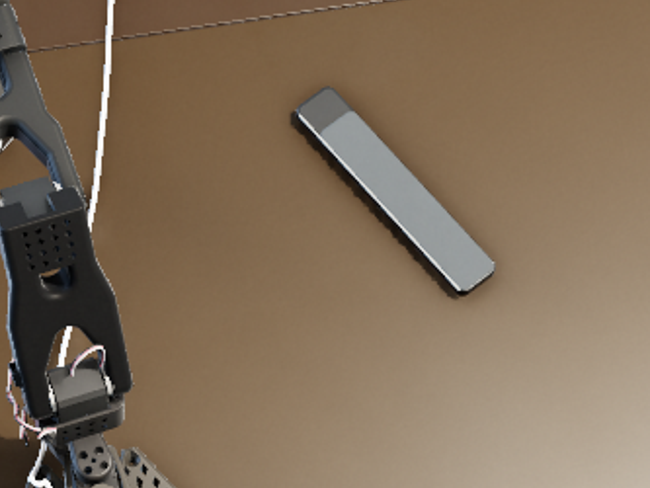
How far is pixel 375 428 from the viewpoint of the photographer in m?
2.374

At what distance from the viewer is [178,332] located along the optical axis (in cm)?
239.4

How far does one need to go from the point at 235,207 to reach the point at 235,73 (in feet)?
0.315

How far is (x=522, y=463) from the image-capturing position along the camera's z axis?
236.9 centimetres

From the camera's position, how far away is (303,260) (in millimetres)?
2419

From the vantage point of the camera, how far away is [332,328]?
2.401 metres

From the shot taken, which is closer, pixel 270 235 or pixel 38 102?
pixel 38 102

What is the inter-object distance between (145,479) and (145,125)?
0.256 m

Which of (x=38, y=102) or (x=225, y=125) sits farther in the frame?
(x=225, y=125)

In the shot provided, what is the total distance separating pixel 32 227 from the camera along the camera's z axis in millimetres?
2148

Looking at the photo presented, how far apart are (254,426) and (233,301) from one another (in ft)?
0.281

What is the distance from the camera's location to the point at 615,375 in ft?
7.863

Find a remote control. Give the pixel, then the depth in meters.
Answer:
[432,225], 2.420 meters

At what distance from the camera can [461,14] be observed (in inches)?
98.39

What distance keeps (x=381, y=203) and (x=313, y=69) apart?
111mm

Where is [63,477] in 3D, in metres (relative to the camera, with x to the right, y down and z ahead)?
(-0.161, 0.143, 2.350)

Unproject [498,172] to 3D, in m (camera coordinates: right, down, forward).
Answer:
(0.111, -0.046, 2.452)
